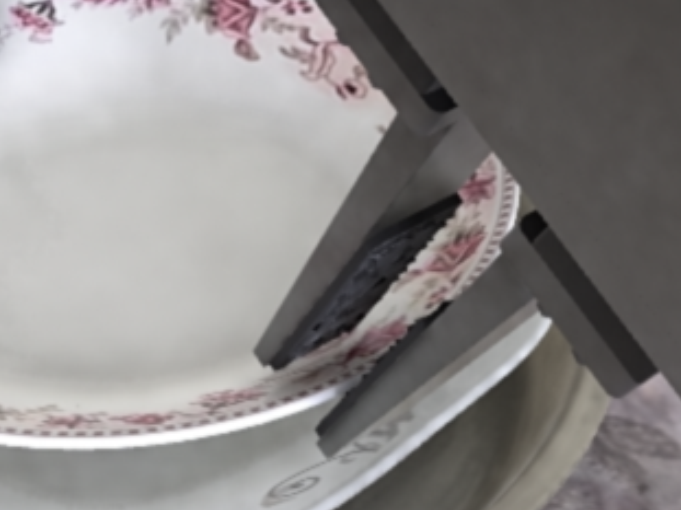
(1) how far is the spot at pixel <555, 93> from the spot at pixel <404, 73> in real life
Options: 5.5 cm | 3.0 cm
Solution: 3.0 cm
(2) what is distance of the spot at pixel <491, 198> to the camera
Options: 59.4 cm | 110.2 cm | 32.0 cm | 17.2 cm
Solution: 32.0 cm
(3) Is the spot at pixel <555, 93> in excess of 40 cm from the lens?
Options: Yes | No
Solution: No
